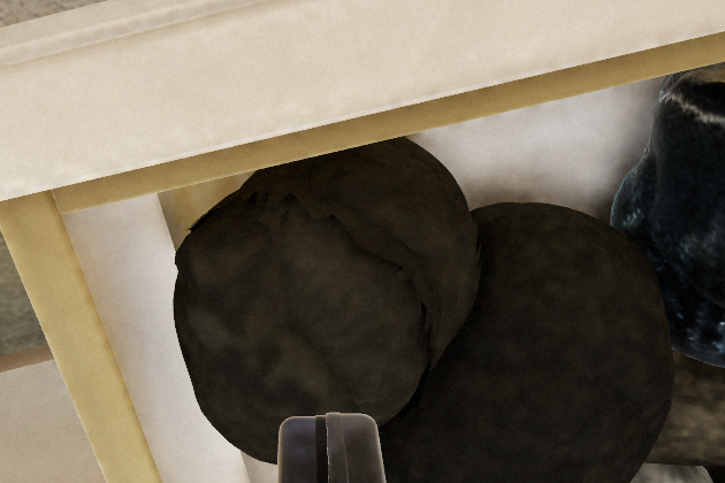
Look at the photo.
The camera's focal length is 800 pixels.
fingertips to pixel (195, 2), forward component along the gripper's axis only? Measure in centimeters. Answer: 6.8 centimeters
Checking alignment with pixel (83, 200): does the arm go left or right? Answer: Left
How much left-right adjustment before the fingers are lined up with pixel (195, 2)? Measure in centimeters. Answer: Left: 2.3 centimeters
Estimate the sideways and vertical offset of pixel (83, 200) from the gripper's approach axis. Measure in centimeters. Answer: Left: 4.6 centimeters; up: 1.7 centimeters
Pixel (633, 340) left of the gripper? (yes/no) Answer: No
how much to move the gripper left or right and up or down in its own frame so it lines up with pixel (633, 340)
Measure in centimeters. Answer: Right: 8.1 centimeters; down: 3.0 centimeters
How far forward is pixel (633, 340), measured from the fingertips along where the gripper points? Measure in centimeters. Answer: 9.2 centimeters
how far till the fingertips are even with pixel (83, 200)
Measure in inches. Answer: 2.5 inches
